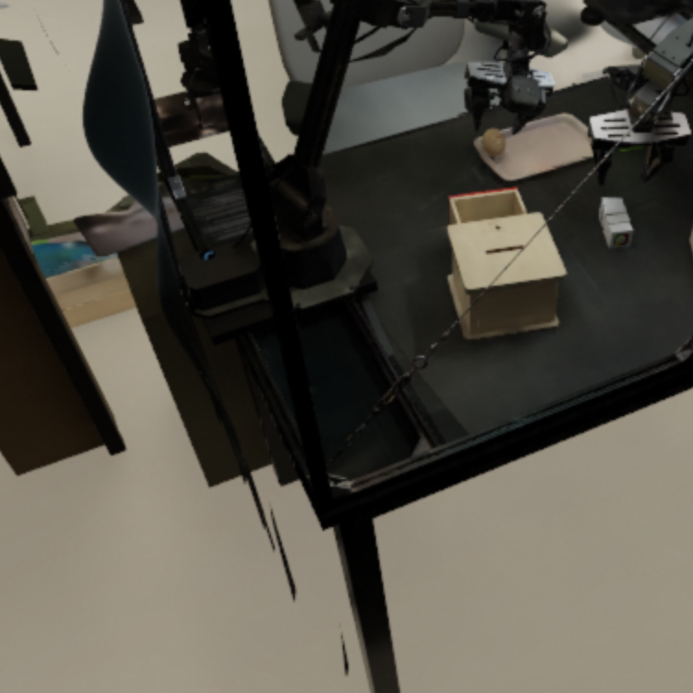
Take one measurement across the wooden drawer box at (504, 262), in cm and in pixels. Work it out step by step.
True span ≈ 16.8 cm
Endpoints: (453, 269), (560, 255)
Span in pixels = √((560 − 453)² + (269 − 255)²) = 108 px
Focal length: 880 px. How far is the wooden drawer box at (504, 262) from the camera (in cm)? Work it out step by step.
Distance from the camera = focal length × true span / span in pixels = 880 × 16.8 / 108 = 136.9 cm
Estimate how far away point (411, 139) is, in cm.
169.9
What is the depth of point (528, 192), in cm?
158.9
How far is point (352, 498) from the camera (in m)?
1.171
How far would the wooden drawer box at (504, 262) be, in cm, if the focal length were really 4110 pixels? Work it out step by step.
Distance from the camera = focal length × true span / span in pixels = 4110 × 16.8 / 108 = 639.3 cm
